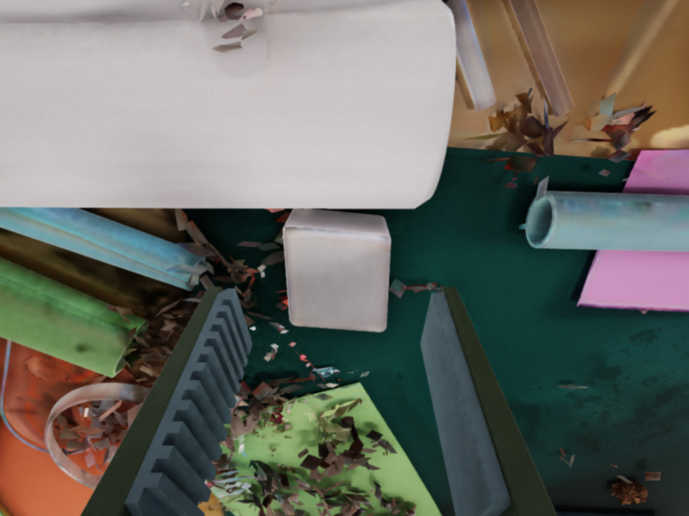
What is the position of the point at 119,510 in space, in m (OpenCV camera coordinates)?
(-0.033, 0.038, 0.048)

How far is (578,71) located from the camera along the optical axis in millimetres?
108

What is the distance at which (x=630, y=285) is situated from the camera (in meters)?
0.138

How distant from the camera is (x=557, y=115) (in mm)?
111

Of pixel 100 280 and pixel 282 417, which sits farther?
pixel 282 417

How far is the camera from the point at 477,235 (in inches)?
5.25

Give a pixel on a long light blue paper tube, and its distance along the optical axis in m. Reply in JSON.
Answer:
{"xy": [628, 224], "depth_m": 0.108}

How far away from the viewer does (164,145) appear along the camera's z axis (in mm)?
82

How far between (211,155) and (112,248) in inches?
2.81

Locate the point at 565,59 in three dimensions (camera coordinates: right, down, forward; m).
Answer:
(0.075, -0.067, 0.107)

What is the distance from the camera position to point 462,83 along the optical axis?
0.111 m

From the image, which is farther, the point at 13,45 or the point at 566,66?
the point at 566,66

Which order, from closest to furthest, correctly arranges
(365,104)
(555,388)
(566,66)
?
(365,104) < (566,66) < (555,388)

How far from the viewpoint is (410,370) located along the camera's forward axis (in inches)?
6.59

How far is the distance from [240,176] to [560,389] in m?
0.192

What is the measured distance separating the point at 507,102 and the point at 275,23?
0.083m

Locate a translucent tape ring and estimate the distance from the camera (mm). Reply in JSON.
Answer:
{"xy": [63, 461], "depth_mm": 185}

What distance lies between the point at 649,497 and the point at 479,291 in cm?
21.8

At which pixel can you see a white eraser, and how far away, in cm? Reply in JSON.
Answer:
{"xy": [338, 254], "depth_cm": 11.3}

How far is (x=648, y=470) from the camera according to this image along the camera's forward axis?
0.665ft
